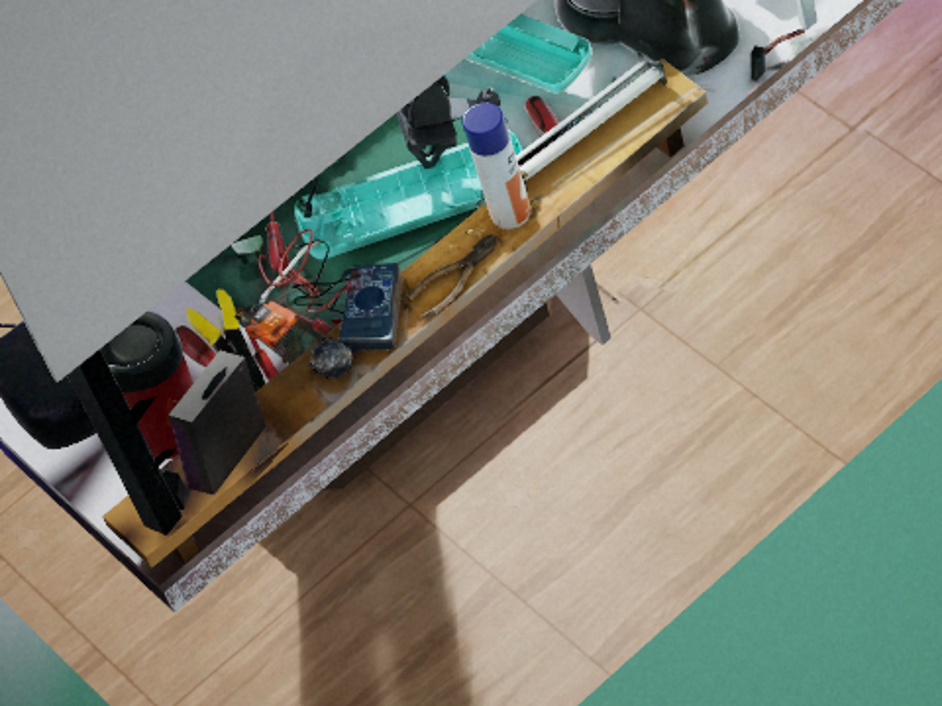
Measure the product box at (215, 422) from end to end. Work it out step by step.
True size ~ 14.5 cm
Edges: (182, 466), (250, 378)
Size in pixels = sqrt((250 - 182)**2 + (466 - 378)**2) = 111 px
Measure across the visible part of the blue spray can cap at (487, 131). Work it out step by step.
True size ~ 7.1 cm
Edges: (478, 104), (495, 154)
Size in pixels = sqrt((495 - 478)**2 + (154 - 104)**2) = 53 px
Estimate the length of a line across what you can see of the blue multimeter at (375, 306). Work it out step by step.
True size ~ 7.4 cm
Edges: (345, 305), (400, 307)
Size in pixels = sqrt((400 - 345)**2 + (307 - 305)**2) = 55 px
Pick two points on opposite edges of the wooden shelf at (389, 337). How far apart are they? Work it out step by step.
True size ~ 102.3 cm
Edges: (131, 549), (697, 86)
Size in pixels = sqrt((697 - 131)**2 + (549 - 86)**2) = 731 px
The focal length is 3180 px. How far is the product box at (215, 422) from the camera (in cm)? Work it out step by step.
Distance from the camera = focal length * true size / size in pixels = 3180 * 14.5 / 111 = 415.4 cm
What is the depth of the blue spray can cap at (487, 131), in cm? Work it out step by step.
Distance from the camera = focal length * true size / size in pixels = 3180 * 7.1 / 53 = 426.0 cm
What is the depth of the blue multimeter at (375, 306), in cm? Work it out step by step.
Distance from the camera = focal length * true size / size in pixels = 3180 * 7.4 / 55 = 427.9 cm
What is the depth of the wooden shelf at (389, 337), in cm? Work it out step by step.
Distance from the camera = focal length * true size / size in pixels = 3180 * 102.3 / 731 = 445.0 cm
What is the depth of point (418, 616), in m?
5.279
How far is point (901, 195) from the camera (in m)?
5.651
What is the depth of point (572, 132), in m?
4.413
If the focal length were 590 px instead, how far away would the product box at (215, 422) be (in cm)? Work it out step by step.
Distance from the camera = focal length * true size / size in pixels = 590 * 14.5 / 111 = 77.1 cm
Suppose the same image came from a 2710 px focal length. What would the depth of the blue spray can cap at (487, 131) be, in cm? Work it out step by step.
Distance from the camera = focal length * true size / size in pixels = 2710 * 7.1 / 53 = 363.0 cm
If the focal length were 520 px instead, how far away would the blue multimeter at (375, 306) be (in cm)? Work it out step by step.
Distance from the camera = focal length * true size / size in pixels = 520 * 7.4 / 55 = 70.0 cm
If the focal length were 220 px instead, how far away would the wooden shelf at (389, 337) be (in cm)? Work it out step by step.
Distance from the camera = focal length * true size / size in pixels = 220 * 102.3 / 731 = 30.8 cm
